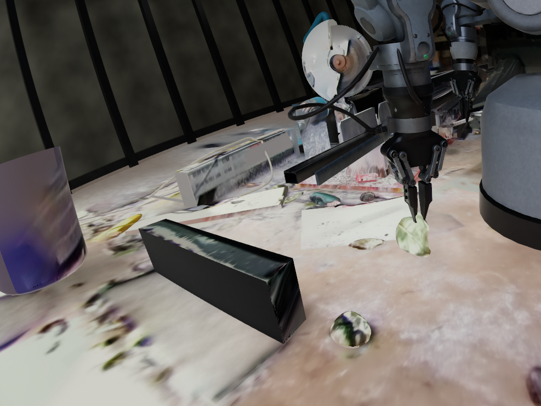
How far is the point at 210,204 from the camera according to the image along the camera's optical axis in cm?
99.6

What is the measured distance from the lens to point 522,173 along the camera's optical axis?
1.308ft

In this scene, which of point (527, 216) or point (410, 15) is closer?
point (410, 15)

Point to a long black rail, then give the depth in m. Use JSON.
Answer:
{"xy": [306, 166], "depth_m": 0.657}

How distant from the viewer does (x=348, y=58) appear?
1.071 metres

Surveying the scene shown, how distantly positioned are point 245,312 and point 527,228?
16.28 inches

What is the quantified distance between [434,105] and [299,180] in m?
0.925

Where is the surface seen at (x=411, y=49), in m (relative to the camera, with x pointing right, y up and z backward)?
(0.156, 0.173, -0.354)

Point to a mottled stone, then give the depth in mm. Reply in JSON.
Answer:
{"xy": [343, 329], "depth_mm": 419}

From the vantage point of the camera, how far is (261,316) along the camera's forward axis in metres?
0.447

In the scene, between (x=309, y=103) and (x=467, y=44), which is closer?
(x=309, y=103)

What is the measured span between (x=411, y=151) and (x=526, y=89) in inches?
8.53

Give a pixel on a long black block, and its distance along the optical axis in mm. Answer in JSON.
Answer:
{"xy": [259, 287], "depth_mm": 420}

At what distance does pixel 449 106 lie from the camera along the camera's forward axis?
1528mm

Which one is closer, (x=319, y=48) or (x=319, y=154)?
(x=319, y=154)

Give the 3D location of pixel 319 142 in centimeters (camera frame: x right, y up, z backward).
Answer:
(16.4, 20.3, -118.0)

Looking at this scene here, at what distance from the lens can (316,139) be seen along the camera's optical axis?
1.166 metres

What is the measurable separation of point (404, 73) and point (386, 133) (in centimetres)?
12.5

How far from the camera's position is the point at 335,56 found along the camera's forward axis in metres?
1.090

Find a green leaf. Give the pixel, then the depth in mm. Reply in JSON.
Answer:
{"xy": [409, 241], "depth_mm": 494}

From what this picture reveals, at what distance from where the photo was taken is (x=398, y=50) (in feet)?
1.237
